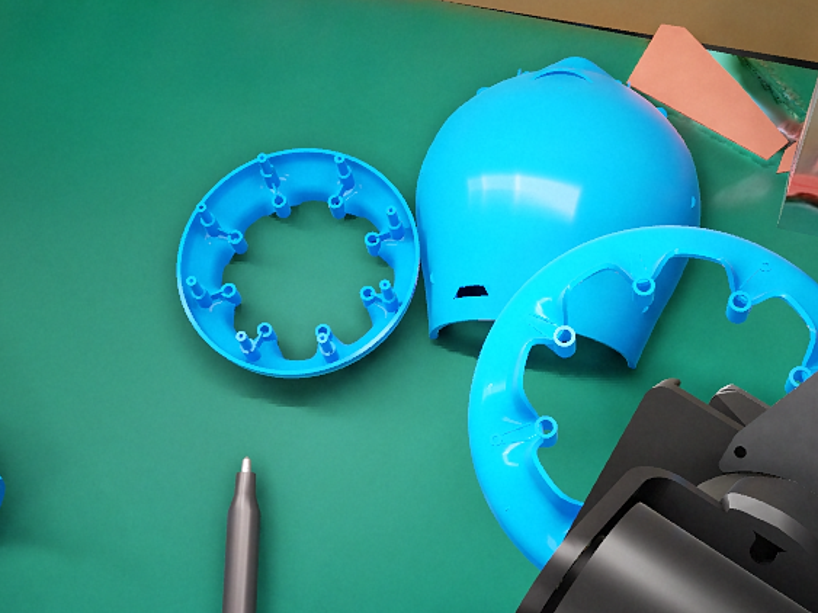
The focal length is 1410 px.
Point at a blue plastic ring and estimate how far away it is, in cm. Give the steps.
Location: (308, 167)
Endpoints: (177, 262), (419, 262)
Size in the image = 419 - 177 = 242 px
Actual size ≈ 11.2 cm
Depth = focal length · actual size / size in the image = 1410 · 11.2 / 242 = 65.3 cm
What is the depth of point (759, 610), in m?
0.302
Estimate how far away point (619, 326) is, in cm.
61.1
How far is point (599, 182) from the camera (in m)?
0.608
